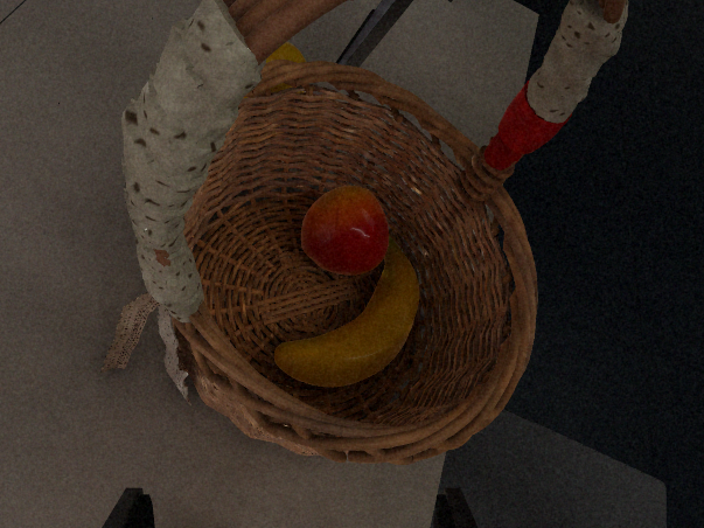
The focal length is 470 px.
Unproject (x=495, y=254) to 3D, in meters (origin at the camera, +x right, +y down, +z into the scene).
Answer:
(0.079, -0.006, 0.269)

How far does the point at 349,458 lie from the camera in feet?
0.616

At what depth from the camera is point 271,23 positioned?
0.284 feet

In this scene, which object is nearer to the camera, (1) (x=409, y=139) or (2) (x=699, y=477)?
(1) (x=409, y=139)

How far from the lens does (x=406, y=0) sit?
299 mm

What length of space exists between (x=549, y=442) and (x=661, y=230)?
47.28 inches

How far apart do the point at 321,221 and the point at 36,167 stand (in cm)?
19.2

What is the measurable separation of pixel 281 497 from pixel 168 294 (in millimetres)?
168

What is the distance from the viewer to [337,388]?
0.300 m

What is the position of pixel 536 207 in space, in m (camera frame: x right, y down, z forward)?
(0.596, -0.184, 1.579)

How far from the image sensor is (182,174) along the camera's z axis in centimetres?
10.5

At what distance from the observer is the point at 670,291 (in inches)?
63.76

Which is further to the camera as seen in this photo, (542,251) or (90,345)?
(542,251)

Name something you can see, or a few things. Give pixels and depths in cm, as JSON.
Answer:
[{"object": "banana", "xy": [348, 351], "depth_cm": 27.5}, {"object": "wicker basket", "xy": [180, 104], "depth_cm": 9.4}]

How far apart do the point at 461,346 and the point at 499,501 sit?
65.3cm

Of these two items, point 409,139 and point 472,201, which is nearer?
point 472,201

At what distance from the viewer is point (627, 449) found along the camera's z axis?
4.311ft

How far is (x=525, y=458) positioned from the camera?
2.803 ft
